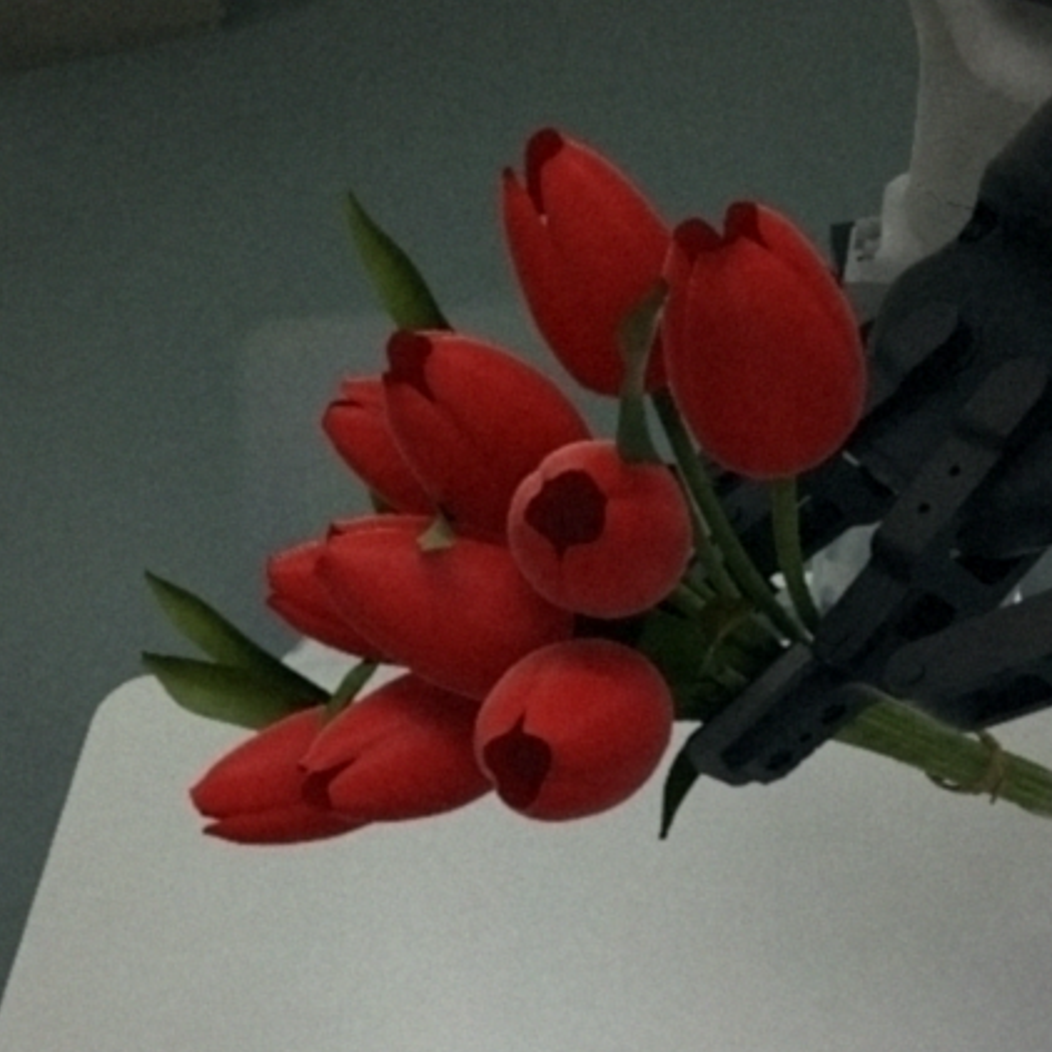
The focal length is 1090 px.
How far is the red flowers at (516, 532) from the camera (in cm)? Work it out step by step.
Physical span ≈ 13.1 cm
Opposite edges: (360, 829), (683, 219)
Apparent span = sqrt((683 - 360)^2 + (829 - 219)^2) = 690 px
Depth = focal length * physical span / apparent span = 1090 * 13.1 / 690 = 20.7 cm
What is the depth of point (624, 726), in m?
0.191
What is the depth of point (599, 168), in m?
0.198
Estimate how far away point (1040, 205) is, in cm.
20.1
